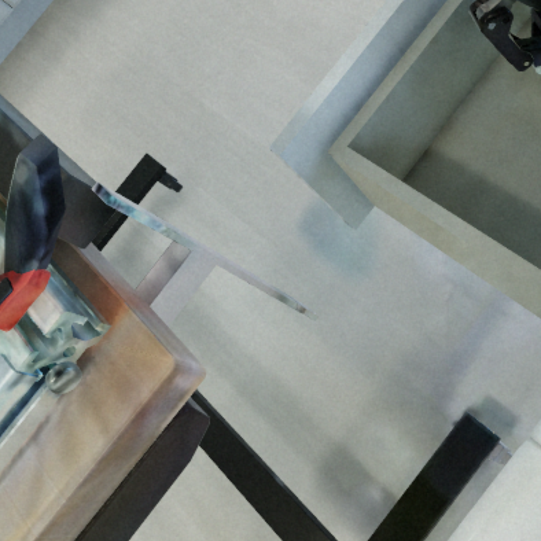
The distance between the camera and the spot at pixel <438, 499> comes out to 103 centimetres.
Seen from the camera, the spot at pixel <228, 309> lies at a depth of 149 centimetres.
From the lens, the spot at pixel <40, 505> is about 32 centimetres away.
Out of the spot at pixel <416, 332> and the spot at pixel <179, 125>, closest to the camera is the spot at pixel <416, 332>.
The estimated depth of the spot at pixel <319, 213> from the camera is 145 centimetres.
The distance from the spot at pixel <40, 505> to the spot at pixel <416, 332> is 101 centimetres.
